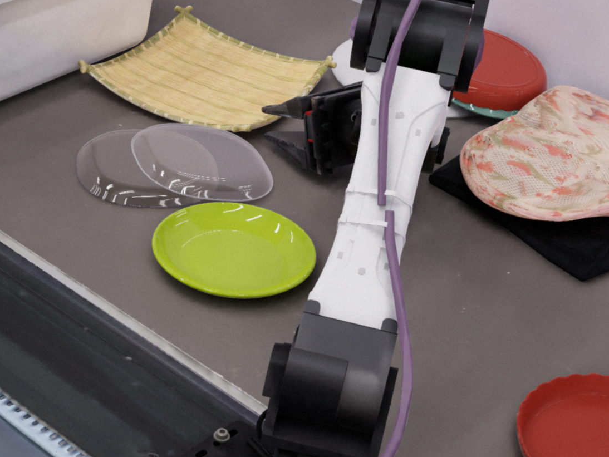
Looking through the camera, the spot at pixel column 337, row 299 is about 3.1 ft away.
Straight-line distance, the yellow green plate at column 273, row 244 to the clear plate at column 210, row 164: 0.4 ft.
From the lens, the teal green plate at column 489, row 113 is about 5.1 ft away.
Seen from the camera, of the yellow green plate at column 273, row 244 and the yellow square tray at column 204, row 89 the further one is the yellow square tray.
